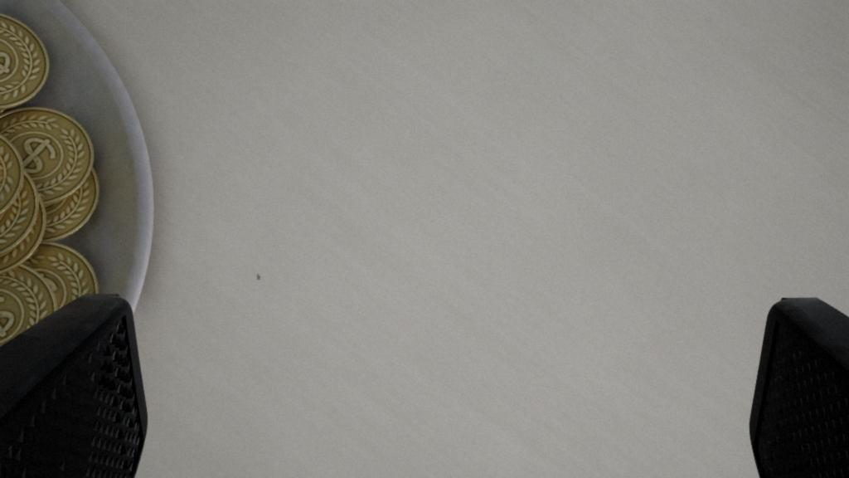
Q1. Distance from the jaw tips to point 636,188 along the approach axis? Reply in plain English.
A1. 236 mm ahead.

Q2. How far does point 636,188 sit to either side of the jaws? Reply in plain English.
A2. 73 mm right.

Q3. Quick one: fingertip distance to point 531,286? Reply in plain English.
A3. 216 mm in a straight line.

Q4. Along the gripper's forward direction, how far do the fingertips have left to point 36,19? Reply in plain English.
A4. 195 mm in the pointing direction.

